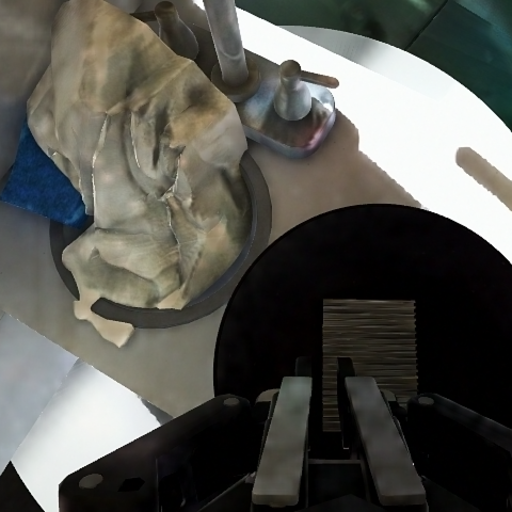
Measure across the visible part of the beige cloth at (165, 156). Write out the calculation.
Actual size ~ 12.6 cm
Endpoints: (69, 180), (245, 137)
Size in the image = sqrt((245 - 69)**2 + (180 - 137)**2) = 181 px
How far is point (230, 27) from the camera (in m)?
0.30
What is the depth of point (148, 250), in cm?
34.0
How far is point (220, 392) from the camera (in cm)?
23.4
